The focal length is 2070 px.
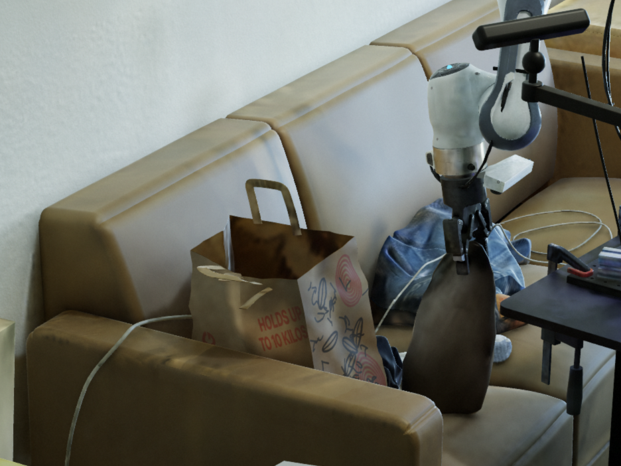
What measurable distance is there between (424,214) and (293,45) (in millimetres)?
438

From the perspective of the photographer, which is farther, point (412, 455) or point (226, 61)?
point (226, 61)

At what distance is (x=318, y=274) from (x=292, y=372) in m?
0.165

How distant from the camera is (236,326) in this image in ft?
10.882

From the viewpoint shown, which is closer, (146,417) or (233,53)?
(146,417)

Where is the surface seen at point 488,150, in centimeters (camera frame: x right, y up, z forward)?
(29.1, 13.5, 337.4)

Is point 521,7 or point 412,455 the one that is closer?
point 412,455

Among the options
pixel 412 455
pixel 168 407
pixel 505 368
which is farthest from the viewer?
pixel 505 368

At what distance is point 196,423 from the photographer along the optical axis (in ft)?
10.740

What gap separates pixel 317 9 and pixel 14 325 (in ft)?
5.793

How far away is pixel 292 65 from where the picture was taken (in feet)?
13.520

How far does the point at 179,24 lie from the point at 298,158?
14.16 inches

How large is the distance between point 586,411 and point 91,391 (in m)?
0.965

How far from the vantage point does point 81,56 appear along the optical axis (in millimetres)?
3459

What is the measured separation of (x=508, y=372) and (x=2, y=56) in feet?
3.753

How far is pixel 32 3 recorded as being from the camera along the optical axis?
130.17 inches

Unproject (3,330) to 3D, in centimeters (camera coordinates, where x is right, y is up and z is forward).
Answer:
(-37.4, -11.9, 251.8)

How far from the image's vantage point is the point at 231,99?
3.931 m

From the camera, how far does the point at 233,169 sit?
12.117 ft

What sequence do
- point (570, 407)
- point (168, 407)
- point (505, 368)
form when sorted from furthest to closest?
point (505, 368)
point (570, 407)
point (168, 407)

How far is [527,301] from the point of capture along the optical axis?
339.9cm

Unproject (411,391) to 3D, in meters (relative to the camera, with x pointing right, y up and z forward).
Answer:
(0.177, -0.276, 3.611)

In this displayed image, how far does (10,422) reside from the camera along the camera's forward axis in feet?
8.432
